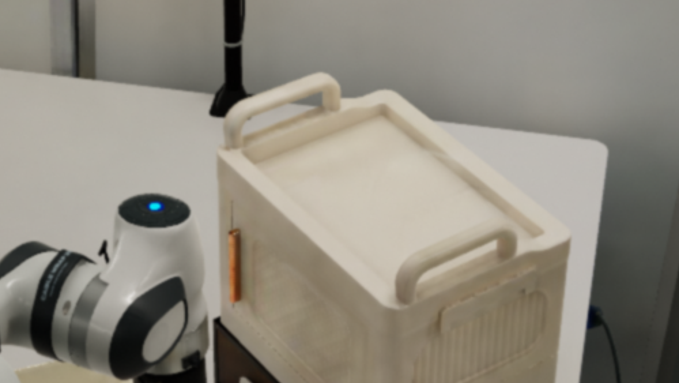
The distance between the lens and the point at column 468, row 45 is 10 feet.
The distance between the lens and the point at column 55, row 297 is 6 feet.
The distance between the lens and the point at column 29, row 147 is 10 feet.
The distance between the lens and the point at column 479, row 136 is 10 feet.
